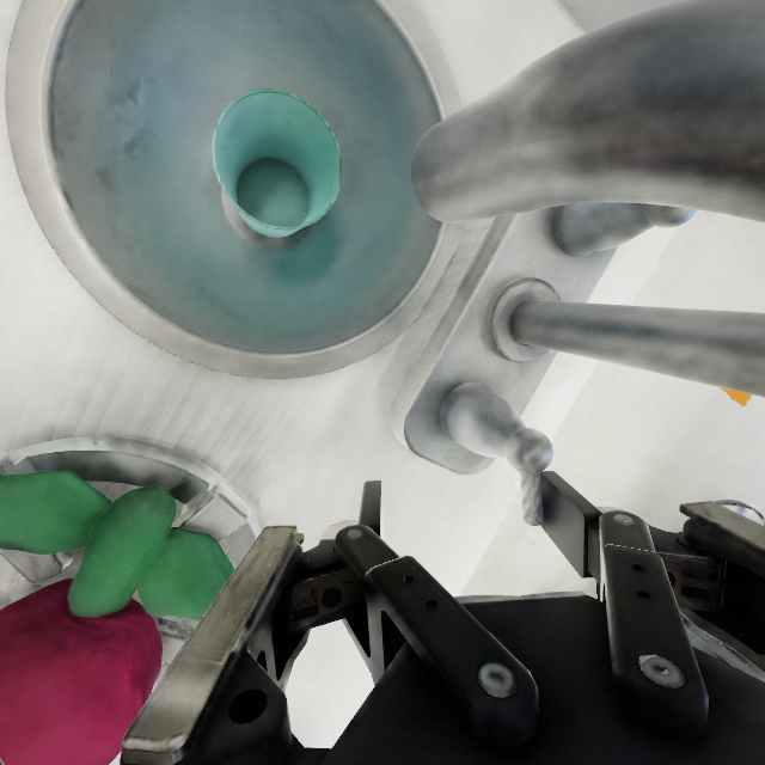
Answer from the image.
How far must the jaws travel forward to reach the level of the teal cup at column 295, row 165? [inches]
2.5 inches more.

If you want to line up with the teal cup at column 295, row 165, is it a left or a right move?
Left!

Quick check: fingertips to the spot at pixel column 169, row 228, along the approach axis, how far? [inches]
1.6 inches along the approach axis.

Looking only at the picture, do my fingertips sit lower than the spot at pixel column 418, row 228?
Yes.

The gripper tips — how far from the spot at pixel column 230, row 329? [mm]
I estimate 122 millimeters.

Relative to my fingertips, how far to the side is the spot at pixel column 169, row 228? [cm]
Best guess: 13.1 centimeters left.

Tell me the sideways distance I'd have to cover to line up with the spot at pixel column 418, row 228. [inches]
Maybe 0.5 inches left.

